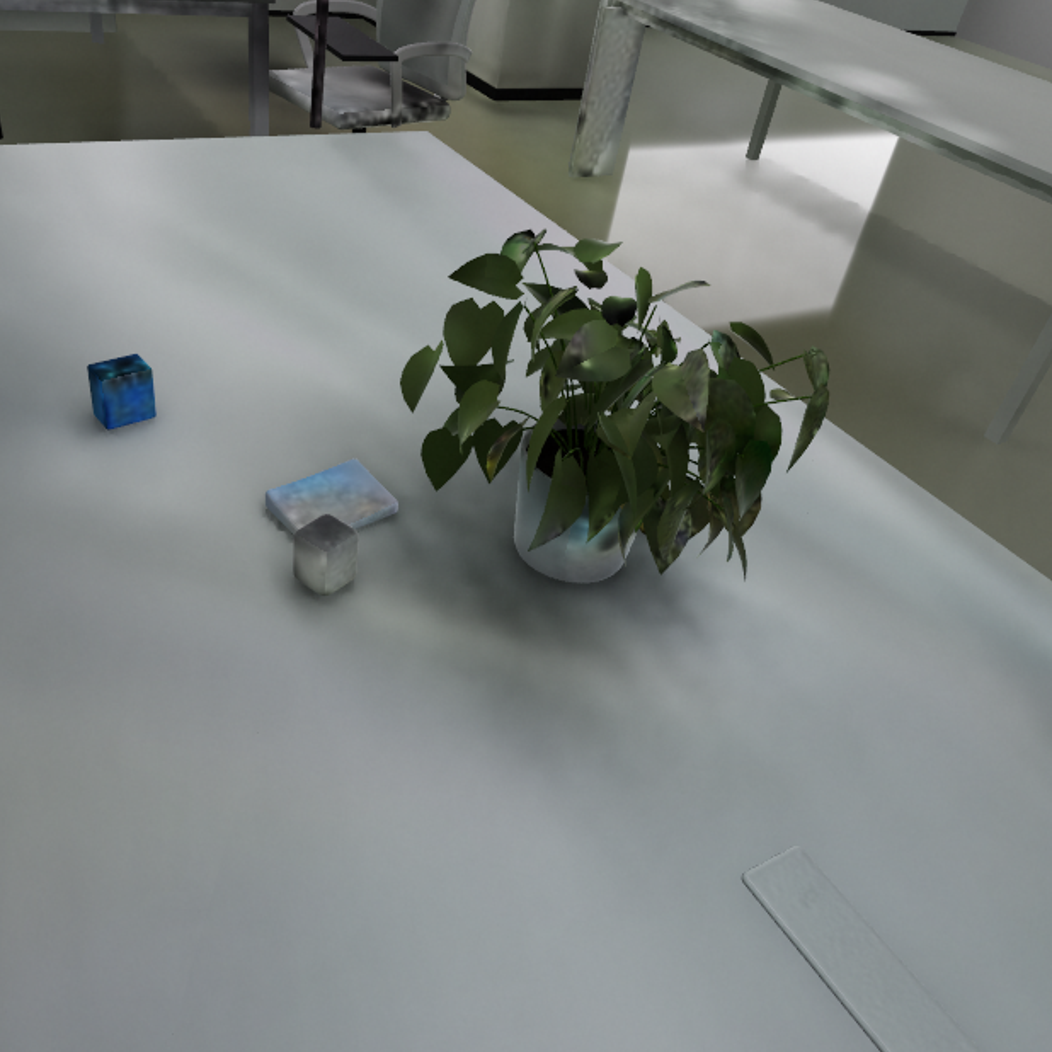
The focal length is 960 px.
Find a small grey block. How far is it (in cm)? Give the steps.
Pixel: (336, 567)
Endpoints: (325, 514), (325, 595)
Apparent size = 595 - 514 = 81 px
Physical size: about 7.9 cm
Distance from the camera = focal length * physical size / apparent size = 960 * 7.9 / 81 = 93.6 cm
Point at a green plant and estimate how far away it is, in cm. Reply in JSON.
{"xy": [596, 497], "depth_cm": 85.9}
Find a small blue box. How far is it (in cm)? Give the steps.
Pixel: (113, 378)
Endpoints: (115, 359), (130, 423)
Apparent size = sqrt((130 - 115)^2 + (423 - 359)^2) = 66 px
Physical size: about 7.4 cm
Distance from the camera = focal length * physical size / apparent size = 960 * 7.4 / 66 = 107.6 cm
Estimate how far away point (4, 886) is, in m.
0.677
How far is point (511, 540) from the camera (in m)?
1.056
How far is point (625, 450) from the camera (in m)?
0.768
